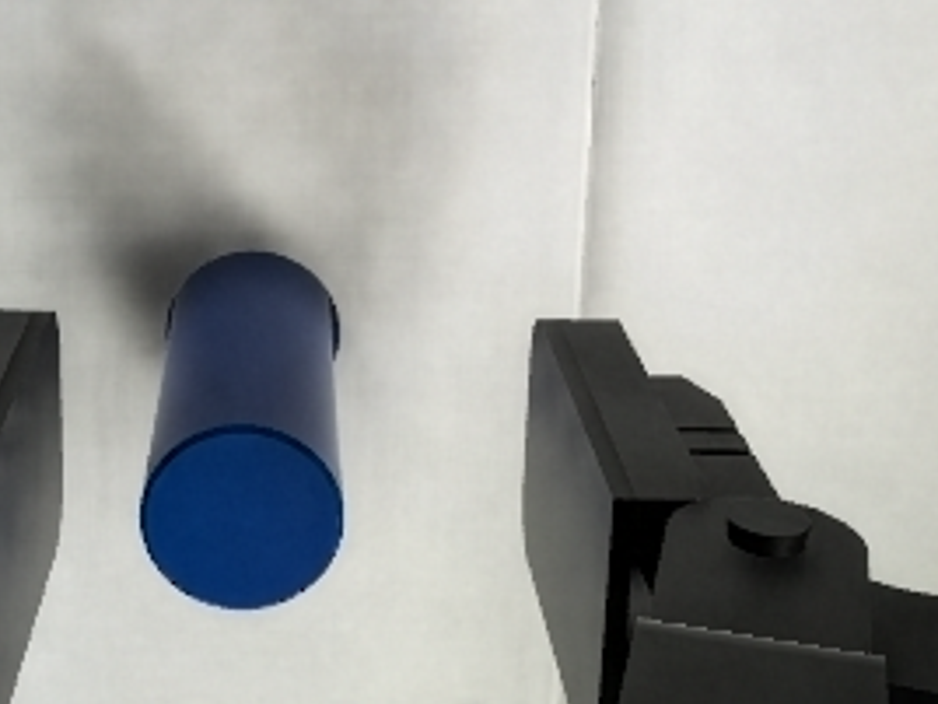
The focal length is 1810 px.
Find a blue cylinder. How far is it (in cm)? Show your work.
Location: (232, 352)
Opposite edges: (154, 430), (338, 430)
Size in the image = 338 - 154 = 184 px
True size ≈ 1.5 cm
Distance from the camera = focal length · true size / size in the image = 1810 · 1.5 / 184 = 14.8 cm
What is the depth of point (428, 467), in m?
0.185
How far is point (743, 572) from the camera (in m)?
0.107
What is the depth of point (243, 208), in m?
0.177
